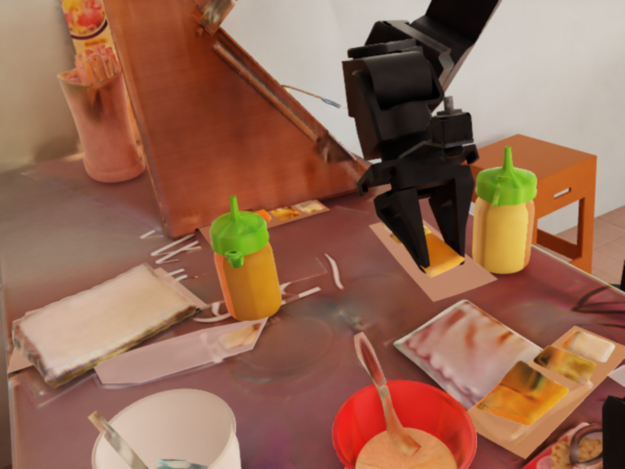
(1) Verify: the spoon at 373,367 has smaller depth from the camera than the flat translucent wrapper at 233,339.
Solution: Yes.
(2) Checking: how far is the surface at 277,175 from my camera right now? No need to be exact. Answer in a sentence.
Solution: The depth is 85 centimeters.
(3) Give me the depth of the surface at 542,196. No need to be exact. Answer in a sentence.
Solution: The depth is 152 centimeters.
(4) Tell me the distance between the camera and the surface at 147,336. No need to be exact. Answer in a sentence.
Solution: It's 63 centimeters away.
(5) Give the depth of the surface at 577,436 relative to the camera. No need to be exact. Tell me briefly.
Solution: 44 centimeters or so.
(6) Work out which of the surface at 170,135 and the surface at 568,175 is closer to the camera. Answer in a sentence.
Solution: The surface at 170,135 is nearer the lens.
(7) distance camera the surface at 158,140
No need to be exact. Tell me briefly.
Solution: Around 77 centimeters.
